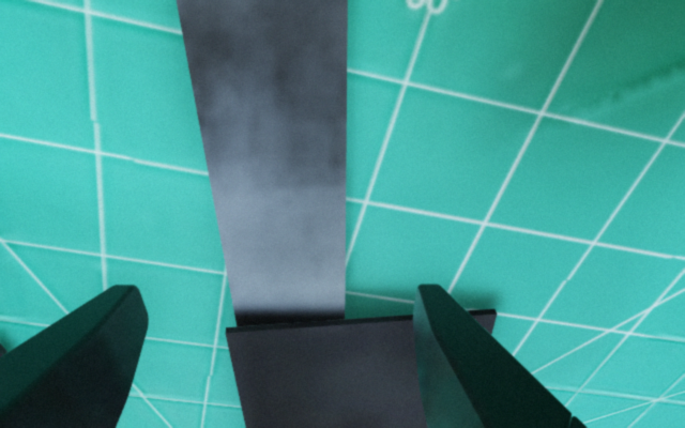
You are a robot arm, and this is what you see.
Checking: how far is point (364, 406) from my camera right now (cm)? 13.6 centimetres
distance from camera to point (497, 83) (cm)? 8.6 centimetres
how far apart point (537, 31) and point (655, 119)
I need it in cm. 3.0 centimetres
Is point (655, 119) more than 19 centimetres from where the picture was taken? nope
